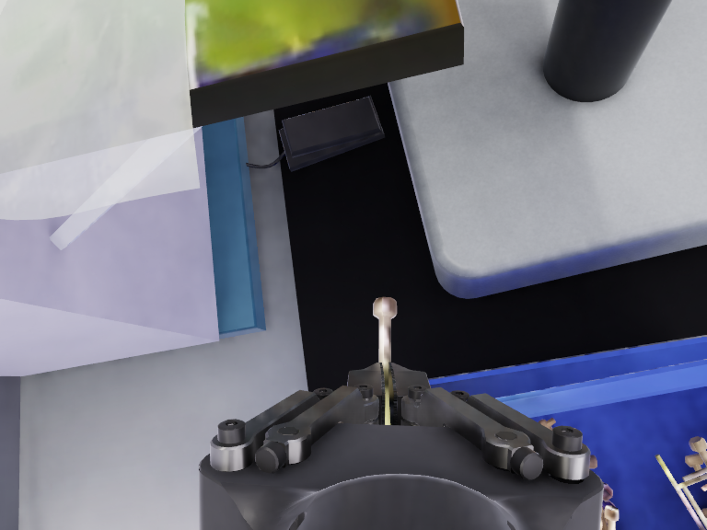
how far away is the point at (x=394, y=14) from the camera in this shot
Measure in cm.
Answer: 23.8 cm
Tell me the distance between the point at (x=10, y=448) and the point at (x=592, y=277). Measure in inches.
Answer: 48.8 in
